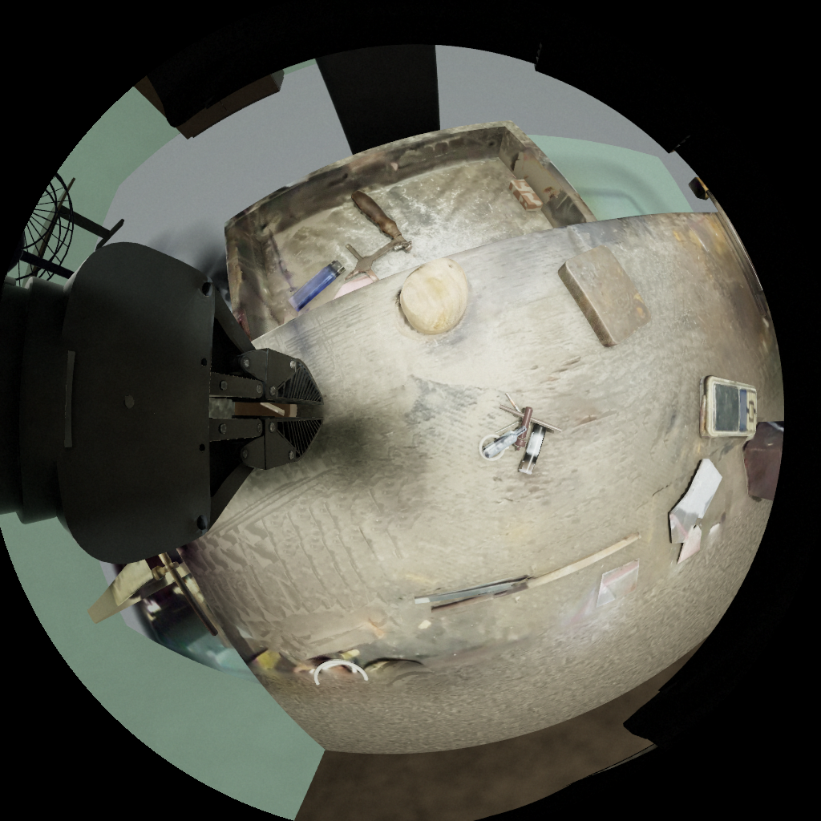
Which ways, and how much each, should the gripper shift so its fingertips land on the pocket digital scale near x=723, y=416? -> Right 0.403m / down 0.001m / forward 0.035m
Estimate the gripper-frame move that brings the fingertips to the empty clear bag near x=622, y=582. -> Right 0.287m / down 0.172m / forward 0.052m
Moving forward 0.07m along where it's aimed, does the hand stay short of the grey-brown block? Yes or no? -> No
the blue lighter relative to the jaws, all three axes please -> Left 0.078m / up 0.167m / forward 0.154m
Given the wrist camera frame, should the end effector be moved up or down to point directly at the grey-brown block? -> Up
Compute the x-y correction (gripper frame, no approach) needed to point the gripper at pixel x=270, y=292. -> Left 0.155m / up 0.184m
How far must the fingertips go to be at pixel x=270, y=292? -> Roughly 0.292m
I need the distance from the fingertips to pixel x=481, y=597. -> Roughly 0.216m
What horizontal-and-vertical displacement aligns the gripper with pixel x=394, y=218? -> Right 0.030m / up 0.285m
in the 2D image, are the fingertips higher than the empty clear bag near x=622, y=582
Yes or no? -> Yes
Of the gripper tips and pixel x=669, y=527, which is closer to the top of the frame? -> The gripper tips
